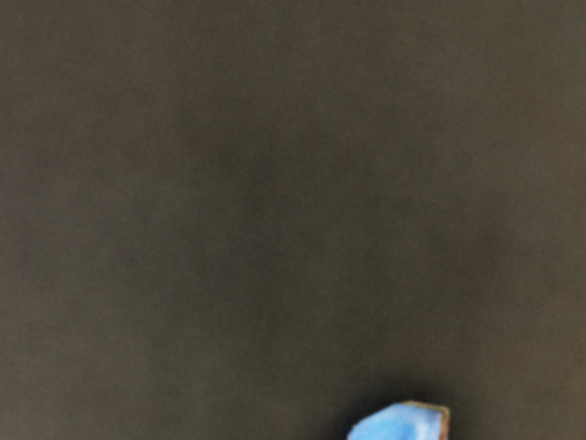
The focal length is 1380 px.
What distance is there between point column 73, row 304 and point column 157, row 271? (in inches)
Approx. 0.6 inches
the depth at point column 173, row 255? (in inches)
Approx. 8.4 inches
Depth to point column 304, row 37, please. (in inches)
Approx. 8.2 inches
